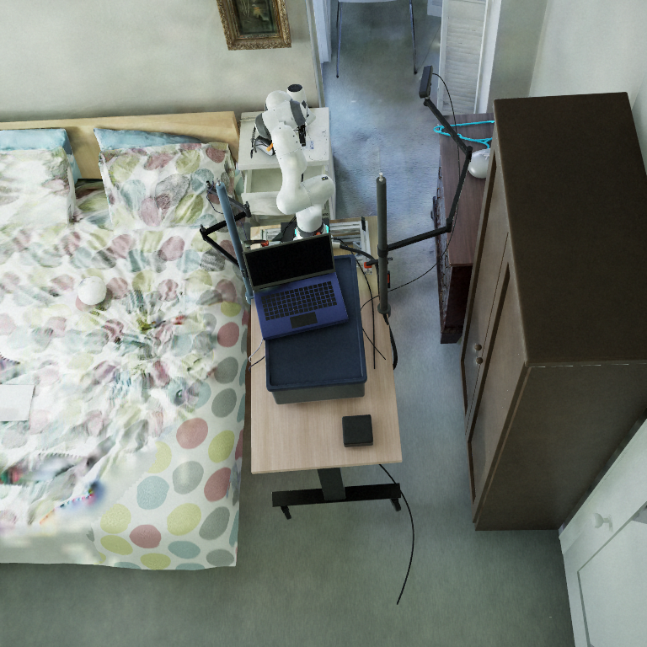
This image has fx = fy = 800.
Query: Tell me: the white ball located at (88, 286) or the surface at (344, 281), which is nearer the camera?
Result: the surface at (344, 281)
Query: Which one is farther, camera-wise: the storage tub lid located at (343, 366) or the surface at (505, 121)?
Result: the storage tub lid located at (343, 366)
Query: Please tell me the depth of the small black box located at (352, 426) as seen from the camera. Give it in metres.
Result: ~3.21 m
